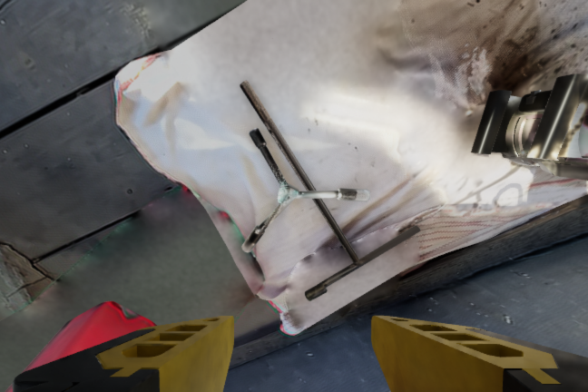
Which way, and how far, should the hand shift sideways to be centered on the grey metal machine component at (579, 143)?
1) 28.8 cm right 2) 28.8 cm left
1) 28.8 cm right

how far sideways is the spot at (352, 57) from the tool tip
1) 7.5 cm left 2) 7.5 cm right
2) 7.5 cm right

how much do we translate the arm in the plane at right angles to the fingers to target the spot at (421, 8)
1) 14.9 cm right, 26.8 cm up 2) 14.9 cm right, 26.8 cm down 3) 14.9 cm left, 26.8 cm up 4) 14.9 cm left, 26.8 cm down
1) 14.9 cm right, 26.8 cm up

Relative to the hand, does the spot at (369, 133) fall on the left or right?
1) right 2) left
1) right

vertical distance from gripper axis to the grey metal machine component (gripper frame)?
1) 10.9 cm up 2) 10.9 cm down
1) 10.9 cm up

Along the approach direction, how far must the gripper still advance to reach the grey metal machine component?
1) 45.6 cm 2) 23.7 cm 3) 12.4 cm
3) 12.4 cm

What advance is still needed to bring the fingertips level with the spot at (421, 8)?
1) 16.0 cm 2) 9.8 cm
1) 16.0 cm

